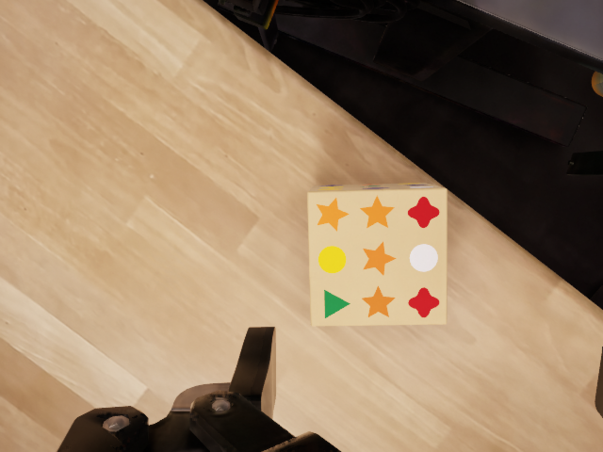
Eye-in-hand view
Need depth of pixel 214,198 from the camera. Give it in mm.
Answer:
295 millimeters.
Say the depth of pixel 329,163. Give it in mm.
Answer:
290 millimeters.
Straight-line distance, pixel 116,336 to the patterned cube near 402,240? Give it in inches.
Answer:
6.4 inches.
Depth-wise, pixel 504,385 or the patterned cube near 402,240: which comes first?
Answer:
The patterned cube near 402,240.
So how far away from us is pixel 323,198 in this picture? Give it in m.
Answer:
0.236 meters.
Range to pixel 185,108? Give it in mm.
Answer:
290 millimeters.
